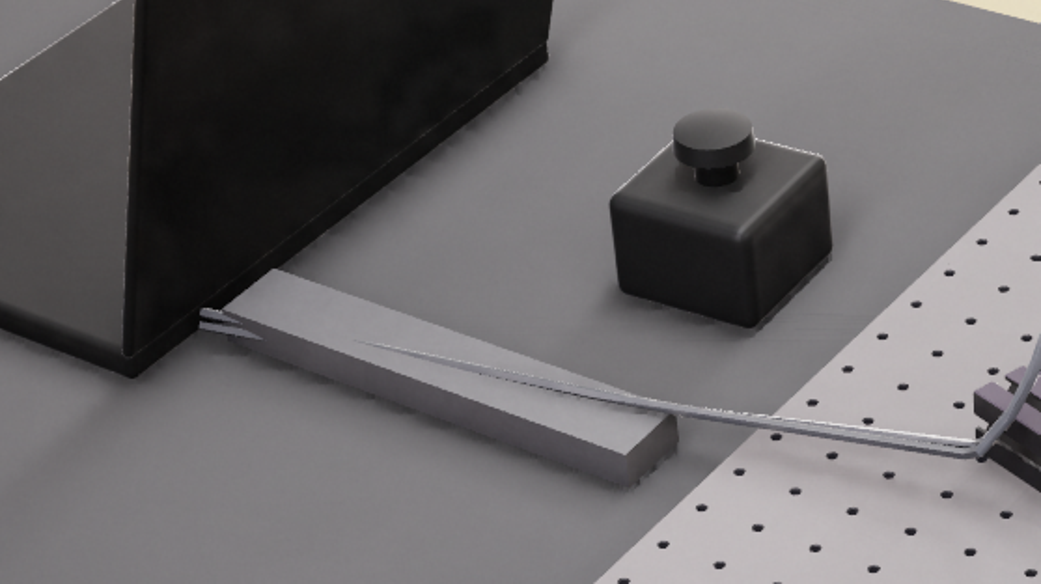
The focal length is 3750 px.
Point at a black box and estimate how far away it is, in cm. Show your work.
Location: (715, 226)
Opposite edges: (651, 302), (789, 147)
Span in the image = √((789 − 651)² + (302 − 147)²) = 208 px
Physical span ≈ 10.1 cm
Depth = focal length × physical span / span in the image = 3750 × 10.1 / 208 = 182.1 cm
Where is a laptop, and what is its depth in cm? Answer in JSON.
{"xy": [303, 36], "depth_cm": 180.3}
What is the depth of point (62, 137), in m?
1.999
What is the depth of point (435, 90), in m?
1.945
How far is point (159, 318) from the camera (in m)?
1.821
